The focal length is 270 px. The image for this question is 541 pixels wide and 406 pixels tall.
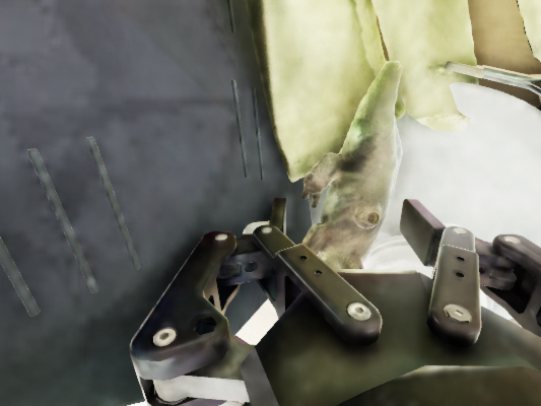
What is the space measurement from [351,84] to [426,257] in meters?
0.095

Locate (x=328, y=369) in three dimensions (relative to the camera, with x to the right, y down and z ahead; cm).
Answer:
(1.4, 3.9, 6.2)

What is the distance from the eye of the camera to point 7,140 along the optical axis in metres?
0.068

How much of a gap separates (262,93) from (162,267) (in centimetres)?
9.6

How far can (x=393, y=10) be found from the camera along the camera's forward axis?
0.108 m

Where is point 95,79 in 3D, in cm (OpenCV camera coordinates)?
(-4.8, -3.4, 8.1)

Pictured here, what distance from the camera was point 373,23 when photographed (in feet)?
0.395

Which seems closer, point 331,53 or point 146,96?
point 146,96

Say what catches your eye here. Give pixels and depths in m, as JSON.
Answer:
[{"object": "toy lizard", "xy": [348, 200], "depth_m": 0.150}]

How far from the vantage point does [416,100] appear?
134mm

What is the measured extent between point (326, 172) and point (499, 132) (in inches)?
3.54

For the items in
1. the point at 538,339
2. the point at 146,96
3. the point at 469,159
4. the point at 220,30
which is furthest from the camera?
the point at 469,159

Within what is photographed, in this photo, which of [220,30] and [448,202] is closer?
[220,30]

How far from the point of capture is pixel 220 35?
0.383 ft

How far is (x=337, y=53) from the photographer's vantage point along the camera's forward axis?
0.414 ft

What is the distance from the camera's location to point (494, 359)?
0.061 metres

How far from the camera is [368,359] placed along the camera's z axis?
64 mm

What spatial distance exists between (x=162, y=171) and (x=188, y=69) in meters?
0.040
